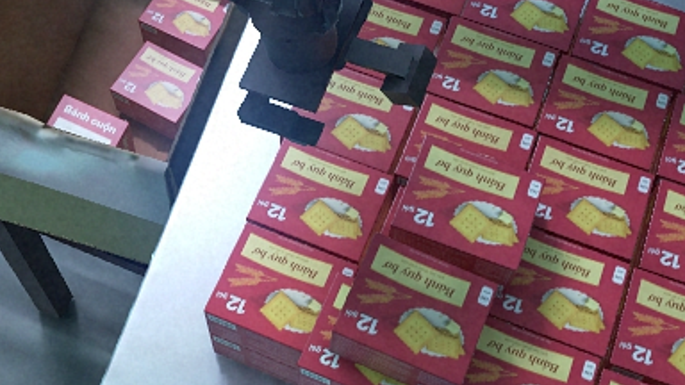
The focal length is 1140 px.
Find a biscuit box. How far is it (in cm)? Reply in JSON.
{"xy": [418, 309], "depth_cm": 91.9}
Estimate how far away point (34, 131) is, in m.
1.231
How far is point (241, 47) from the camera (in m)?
1.260
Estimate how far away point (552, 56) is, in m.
1.107
